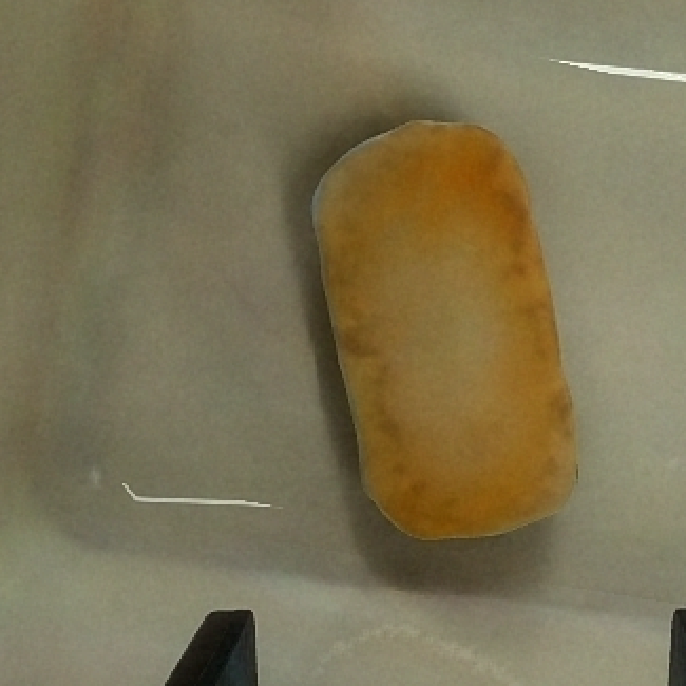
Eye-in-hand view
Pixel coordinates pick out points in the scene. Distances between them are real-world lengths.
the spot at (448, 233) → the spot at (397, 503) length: 2.7 in
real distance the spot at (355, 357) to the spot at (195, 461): 2.5 in
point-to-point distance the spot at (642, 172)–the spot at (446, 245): 3.1 in
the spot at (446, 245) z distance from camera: 11.5 in
